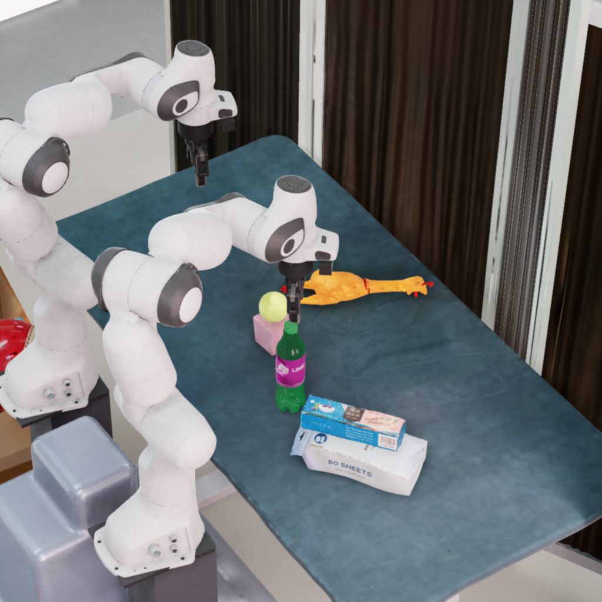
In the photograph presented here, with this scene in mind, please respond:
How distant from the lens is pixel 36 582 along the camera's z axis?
4437 millimetres

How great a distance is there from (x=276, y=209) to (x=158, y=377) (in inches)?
17.90

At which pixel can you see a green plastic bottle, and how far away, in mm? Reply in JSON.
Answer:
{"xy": [291, 364], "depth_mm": 4469}

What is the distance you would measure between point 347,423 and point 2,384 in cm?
78.1

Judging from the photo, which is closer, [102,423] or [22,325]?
[102,423]

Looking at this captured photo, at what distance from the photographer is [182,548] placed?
4268 mm

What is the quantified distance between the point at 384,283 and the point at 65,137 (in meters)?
0.96

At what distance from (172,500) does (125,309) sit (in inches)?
19.32

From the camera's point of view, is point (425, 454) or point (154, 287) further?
point (425, 454)

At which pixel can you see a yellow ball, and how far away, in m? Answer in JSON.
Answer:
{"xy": [273, 300], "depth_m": 4.642}

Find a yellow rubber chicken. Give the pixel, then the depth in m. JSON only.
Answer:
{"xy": [334, 290], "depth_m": 4.792}

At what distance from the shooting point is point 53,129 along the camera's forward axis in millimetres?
4140

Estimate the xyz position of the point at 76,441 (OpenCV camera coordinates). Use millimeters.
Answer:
(-470, 295, 4469)

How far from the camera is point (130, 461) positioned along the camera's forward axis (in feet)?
14.57

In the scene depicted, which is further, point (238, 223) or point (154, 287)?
point (238, 223)

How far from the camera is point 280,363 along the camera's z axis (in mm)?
4482

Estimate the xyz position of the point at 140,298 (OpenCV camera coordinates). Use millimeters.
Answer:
(-288, -5, 3834)

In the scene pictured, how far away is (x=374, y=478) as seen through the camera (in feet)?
14.44

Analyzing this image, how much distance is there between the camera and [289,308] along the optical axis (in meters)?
4.35

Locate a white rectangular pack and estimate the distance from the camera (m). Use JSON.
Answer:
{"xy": [375, 466], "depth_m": 4.376}

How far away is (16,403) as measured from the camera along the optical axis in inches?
179.62
